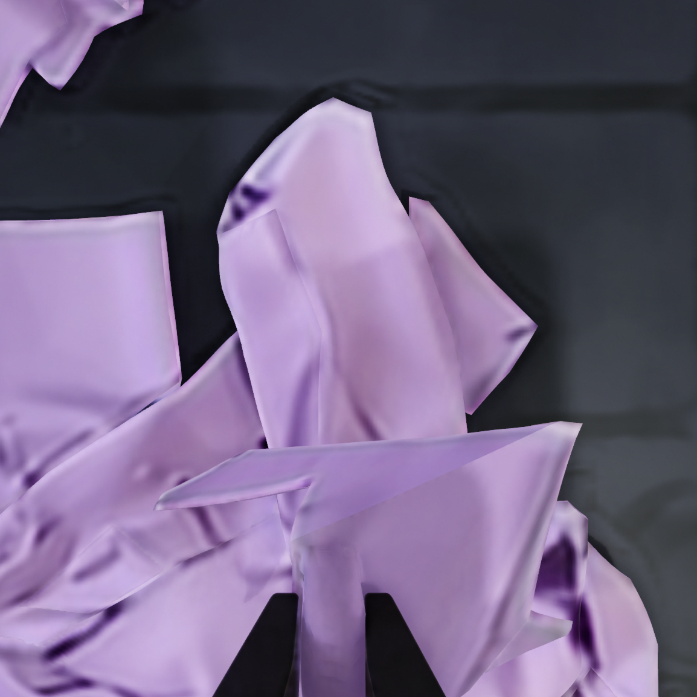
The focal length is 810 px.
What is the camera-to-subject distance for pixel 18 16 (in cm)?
19.8

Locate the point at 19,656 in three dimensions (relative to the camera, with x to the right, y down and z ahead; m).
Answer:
(-0.084, 0.079, 0.208)

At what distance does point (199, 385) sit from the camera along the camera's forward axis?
0.672 ft

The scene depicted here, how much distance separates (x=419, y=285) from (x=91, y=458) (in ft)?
0.304

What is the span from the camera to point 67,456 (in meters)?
0.209

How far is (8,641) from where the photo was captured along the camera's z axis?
20.9 centimetres

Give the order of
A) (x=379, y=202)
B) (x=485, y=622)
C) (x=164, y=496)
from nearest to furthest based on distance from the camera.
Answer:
(x=485, y=622) → (x=164, y=496) → (x=379, y=202)

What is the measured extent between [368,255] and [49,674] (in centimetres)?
13.2

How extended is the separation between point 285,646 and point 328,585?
0.41 inches

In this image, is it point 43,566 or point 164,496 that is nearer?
point 164,496

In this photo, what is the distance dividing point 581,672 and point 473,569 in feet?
0.308

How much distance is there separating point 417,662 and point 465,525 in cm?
2.4

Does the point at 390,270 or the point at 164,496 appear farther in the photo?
the point at 390,270

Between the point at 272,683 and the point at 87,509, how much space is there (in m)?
0.113

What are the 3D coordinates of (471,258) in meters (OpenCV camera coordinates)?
(0.031, -0.023, 0.204)

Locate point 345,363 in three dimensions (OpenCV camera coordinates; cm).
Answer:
(-0.1, 0.4, 19.9)

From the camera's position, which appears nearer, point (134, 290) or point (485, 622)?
point (485, 622)

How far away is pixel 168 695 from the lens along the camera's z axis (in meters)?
0.199

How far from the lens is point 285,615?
0.119 metres

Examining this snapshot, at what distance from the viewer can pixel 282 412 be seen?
0.199m

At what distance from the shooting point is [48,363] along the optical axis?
0.680 feet

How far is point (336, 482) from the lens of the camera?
132mm

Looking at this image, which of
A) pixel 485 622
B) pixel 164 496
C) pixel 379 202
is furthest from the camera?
pixel 379 202
